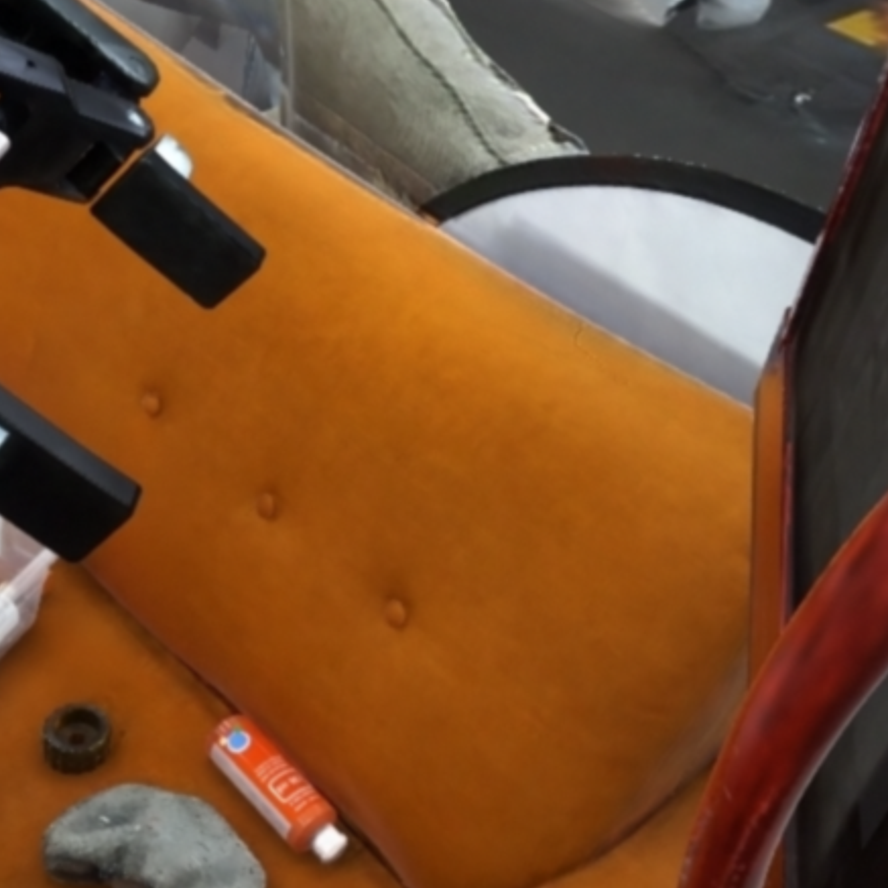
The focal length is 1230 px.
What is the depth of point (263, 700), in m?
1.12
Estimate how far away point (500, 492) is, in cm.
99.0
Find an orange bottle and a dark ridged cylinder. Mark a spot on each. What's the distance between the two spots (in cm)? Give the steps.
Orange bottle: pixel (293, 799), depth ≈ 108.3 cm
Dark ridged cylinder: pixel (74, 724), depth ≈ 113.6 cm
Offset across the image ≈ 22.0 cm
Depth offset = 113.6 − 108.3 = 5.3 cm
Straight-line distance = √(offset across the image² + depth offset²) = √(22.0² + 5.3²) = 22.6 cm
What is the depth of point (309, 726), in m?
1.08
